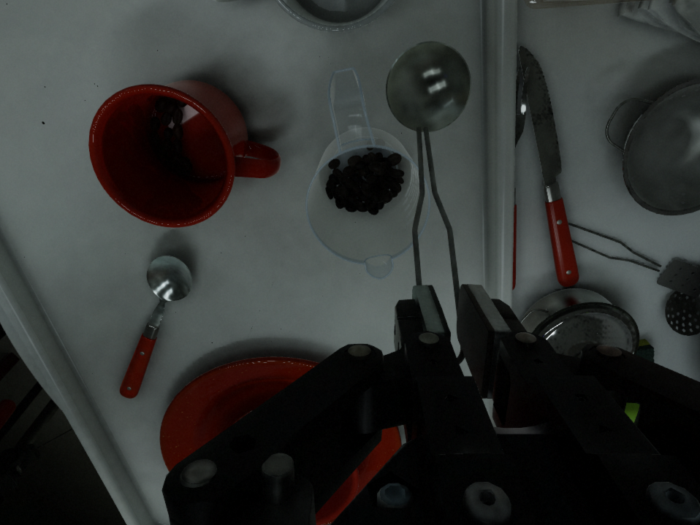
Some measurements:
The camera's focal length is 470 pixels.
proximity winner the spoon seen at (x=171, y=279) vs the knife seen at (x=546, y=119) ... the knife
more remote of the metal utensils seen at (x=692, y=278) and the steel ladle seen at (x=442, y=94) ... the metal utensils
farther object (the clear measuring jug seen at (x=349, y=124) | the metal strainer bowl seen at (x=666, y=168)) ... the metal strainer bowl
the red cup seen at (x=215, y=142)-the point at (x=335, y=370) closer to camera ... the point at (x=335, y=370)
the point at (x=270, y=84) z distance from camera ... 356 millimetres
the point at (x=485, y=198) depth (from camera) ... 395 millimetres
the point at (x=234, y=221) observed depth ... 407 millimetres
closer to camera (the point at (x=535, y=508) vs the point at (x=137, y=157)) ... the point at (x=535, y=508)
